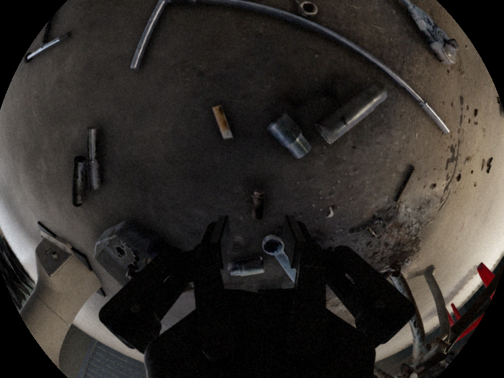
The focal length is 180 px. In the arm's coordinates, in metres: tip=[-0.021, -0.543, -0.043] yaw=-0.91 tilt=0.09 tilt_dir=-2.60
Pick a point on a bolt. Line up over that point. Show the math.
Bolt: pixel (256, 213)
Where the gripper would land: (256, 203)
Gap right in the image ≈ 0.001 m
Gap up in the image ≈ -0.012 m
Image right, in the arm's axes = (cos(yaw), sin(yaw)) = (cos(-0.91), sin(-0.91)) = (0.614, -0.790)
Image up, in the arm's axes = (-sin(yaw), cos(yaw)) = (0.790, 0.614)
Move = gap right × image right + gap up × image up = 0.001 × (0.614, -0.790) + (-0.012) × (0.790, 0.614) = (-0.009, -0.008) m
Goal = tip + move = (-0.021, -0.543) + (-0.009, -0.008) = (-0.030, -0.551) m
Length of the move = √((-0.009)² + (-0.008)²) = 0.012 m
Already lined up (within 0.02 m)? 0.012 < 0.02, so yes
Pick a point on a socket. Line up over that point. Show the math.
Socket: pixel (235, 268)
Where the gripper would land: (256, 203)
Gap right in the image ≈ -0.024 m
Gap up in the image ≈ -0.089 m
Image right, in the arm's axes = (cos(yaw), sin(yaw)) = (cos(-0.91), sin(-0.91)) = (0.614, -0.790)
Image up, in the arm's axes = (-sin(yaw), cos(yaw)) = (0.790, 0.614)
Move = gap right × image right + gap up × image up = -0.024 × (0.614, -0.790) + (-0.089) × (0.790, 0.614) = (-0.085, -0.036) m
Goal = tip + move = (-0.021, -0.543) + (-0.085, -0.036) = (-0.106, -0.579) m
Length of the move = √((-0.085)² + (-0.036)²) = 0.092 m
Already lined up (within 0.02 m)? 0.092 ≥ 0.02, so no
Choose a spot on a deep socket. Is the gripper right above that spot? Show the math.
Deep socket: pixel (338, 122)
Where the gripper would land: (256, 203)
Gap right in the image ≈ 0.064 m
Gap up in the image ≈ 0.079 m
Image right, in the arm's axes = (cos(yaw), sin(yaw)) = (cos(-0.91), sin(-0.91)) = (0.614, -0.790)
Image up, in the arm's axes = (-sin(yaw), cos(yaw)) = (0.790, 0.614)
Move = gap right × image right + gap up × image up = 0.064 × (0.614, -0.790) + 0.079 × (0.790, 0.614) = (0.102, -0.002) m
Goal = tip + move = (-0.021, -0.543) + (0.102, -0.002) = (0.081, -0.545) m
Length of the move = √(0.102² + (-0.002)²) = 0.102 m
Lined up (within 0.02 m)? 0.102 ≥ 0.02, so no
